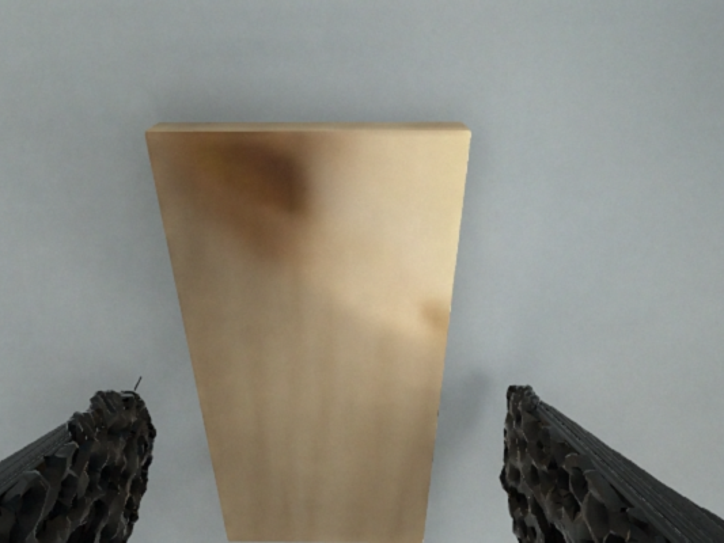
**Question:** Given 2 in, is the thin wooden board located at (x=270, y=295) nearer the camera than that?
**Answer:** No

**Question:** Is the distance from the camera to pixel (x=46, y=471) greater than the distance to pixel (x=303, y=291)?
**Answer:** No

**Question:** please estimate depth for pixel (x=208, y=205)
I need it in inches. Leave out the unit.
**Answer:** 3.0

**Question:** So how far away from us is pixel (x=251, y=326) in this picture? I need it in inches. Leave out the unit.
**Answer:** 3.4

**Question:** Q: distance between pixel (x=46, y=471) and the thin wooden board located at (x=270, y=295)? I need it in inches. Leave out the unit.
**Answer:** 1.6

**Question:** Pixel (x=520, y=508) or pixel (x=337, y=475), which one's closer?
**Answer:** pixel (x=520, y=508)

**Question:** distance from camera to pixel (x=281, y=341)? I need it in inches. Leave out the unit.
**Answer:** 3.5

